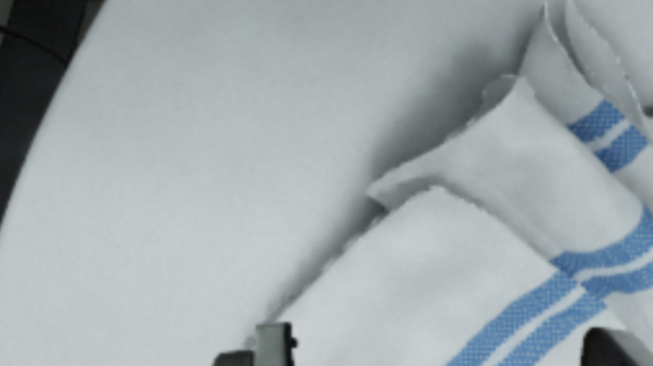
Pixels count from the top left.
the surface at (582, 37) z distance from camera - 13.9 inches.
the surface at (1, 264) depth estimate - 13.9 inches.
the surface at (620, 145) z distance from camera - 13.4 inches.
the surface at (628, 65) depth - 14.4 inches.
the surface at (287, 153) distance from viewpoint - 14.1 inches.
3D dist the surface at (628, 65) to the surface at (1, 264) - 9.9 inches.
